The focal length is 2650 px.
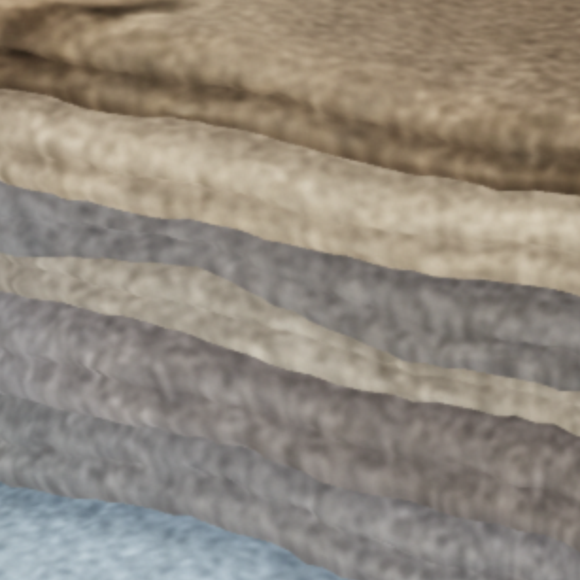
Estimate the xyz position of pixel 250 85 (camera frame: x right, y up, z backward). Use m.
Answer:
(-0.008, 0.041, -0.534)

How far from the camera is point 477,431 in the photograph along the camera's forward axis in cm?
55.9

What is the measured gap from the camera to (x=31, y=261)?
22.98 inches

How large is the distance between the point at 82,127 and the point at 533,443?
0.376 feet

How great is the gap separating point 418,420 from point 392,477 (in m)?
0.01

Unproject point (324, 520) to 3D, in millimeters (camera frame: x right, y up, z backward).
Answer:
(8, -51, -587)

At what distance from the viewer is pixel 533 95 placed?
52.3cm

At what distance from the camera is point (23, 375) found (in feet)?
1.97

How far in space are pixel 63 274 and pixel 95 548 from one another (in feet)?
0.22

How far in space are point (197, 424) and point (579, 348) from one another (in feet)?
0.32

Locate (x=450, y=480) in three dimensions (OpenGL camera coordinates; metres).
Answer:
(0.034, -0.041, -0.565)

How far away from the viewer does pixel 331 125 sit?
21.01 inches

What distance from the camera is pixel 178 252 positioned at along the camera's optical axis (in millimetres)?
571

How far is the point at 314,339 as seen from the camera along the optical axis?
56.3cm

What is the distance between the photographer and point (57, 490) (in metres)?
0.62

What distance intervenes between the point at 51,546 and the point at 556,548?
118 mm

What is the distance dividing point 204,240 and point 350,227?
41mm

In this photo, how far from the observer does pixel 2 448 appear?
61.9 centimetres
